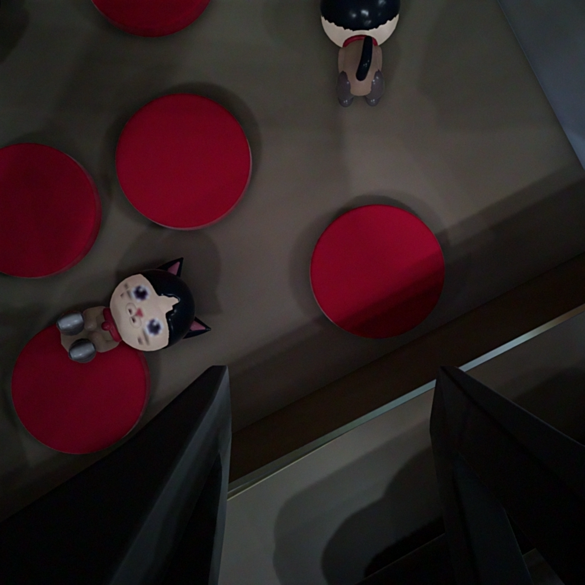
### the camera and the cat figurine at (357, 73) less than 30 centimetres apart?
Yes.

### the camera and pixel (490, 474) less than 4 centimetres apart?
No.

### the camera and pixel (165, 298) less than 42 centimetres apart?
Yes.

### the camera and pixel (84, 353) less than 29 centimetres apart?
Yes.

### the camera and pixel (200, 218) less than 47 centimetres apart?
Yes.

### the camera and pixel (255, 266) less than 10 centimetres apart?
No.

